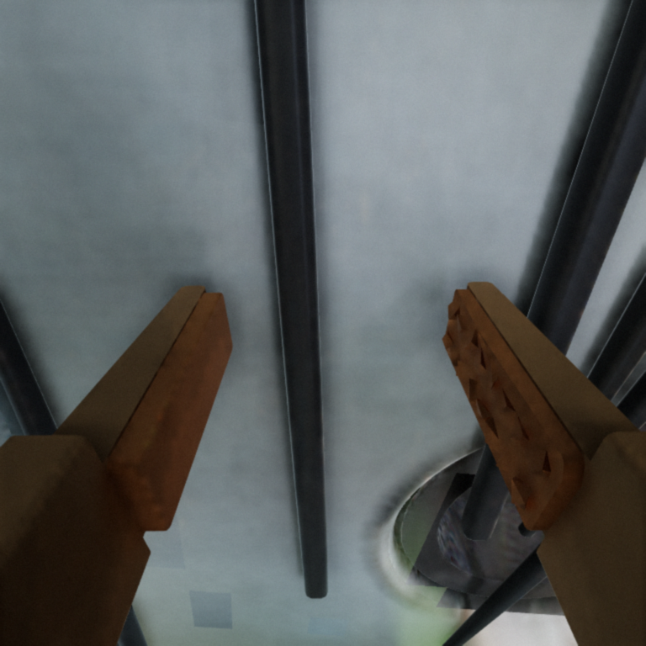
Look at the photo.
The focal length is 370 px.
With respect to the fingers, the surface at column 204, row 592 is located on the left.
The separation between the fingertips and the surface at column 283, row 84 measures 3.7 cm.
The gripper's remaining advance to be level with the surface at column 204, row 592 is 0.6 cm.
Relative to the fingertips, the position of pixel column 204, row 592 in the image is lower.
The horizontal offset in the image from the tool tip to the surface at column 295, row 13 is 0.6 cm left.
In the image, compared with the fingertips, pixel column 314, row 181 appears higher.
